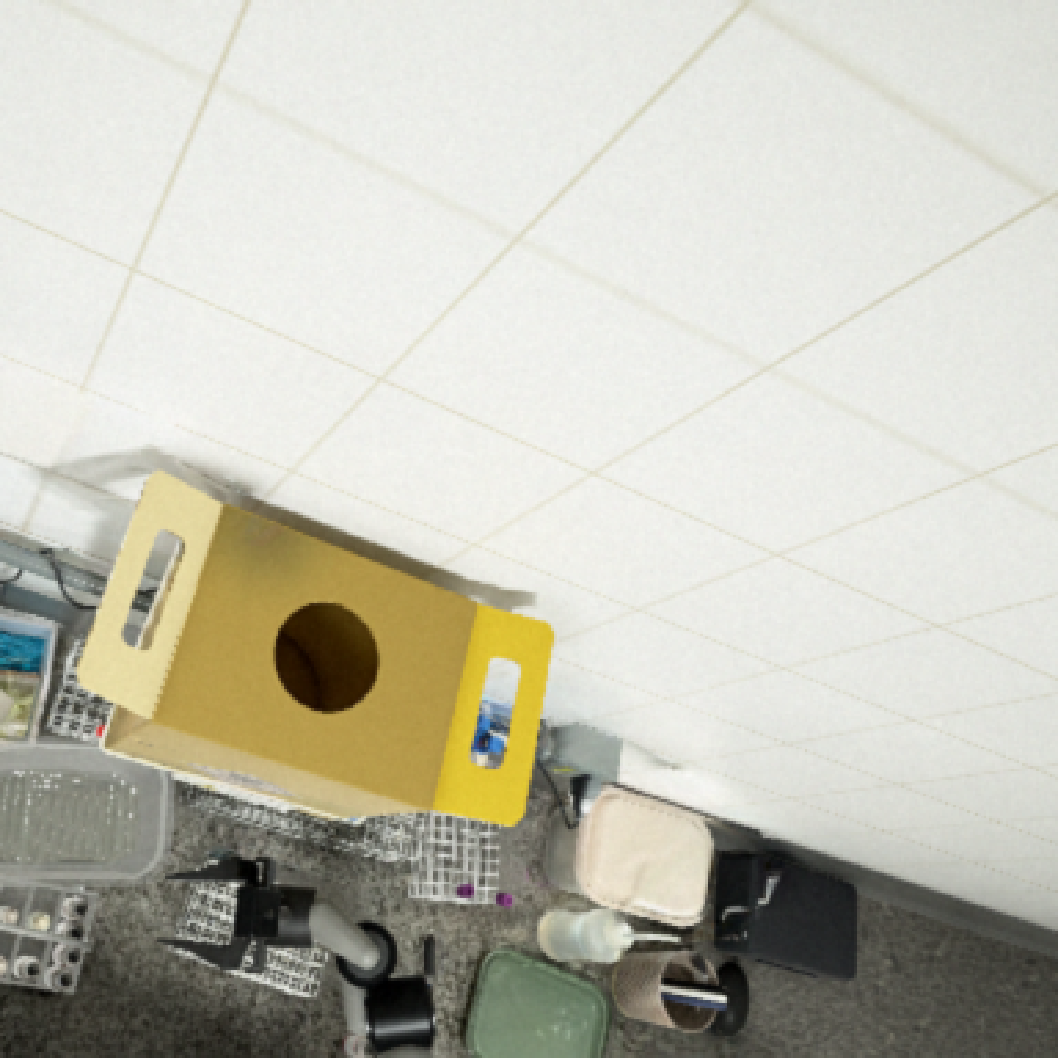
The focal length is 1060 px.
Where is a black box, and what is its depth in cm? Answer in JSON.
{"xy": [753, 899], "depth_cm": 150.6}
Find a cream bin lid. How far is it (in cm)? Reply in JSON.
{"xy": [648, 836], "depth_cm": 138.5}
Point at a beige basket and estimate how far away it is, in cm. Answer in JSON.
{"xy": [692, 965], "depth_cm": 142.4}
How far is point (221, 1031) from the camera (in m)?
1.222
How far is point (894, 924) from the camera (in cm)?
170.5
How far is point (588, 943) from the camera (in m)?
1.329
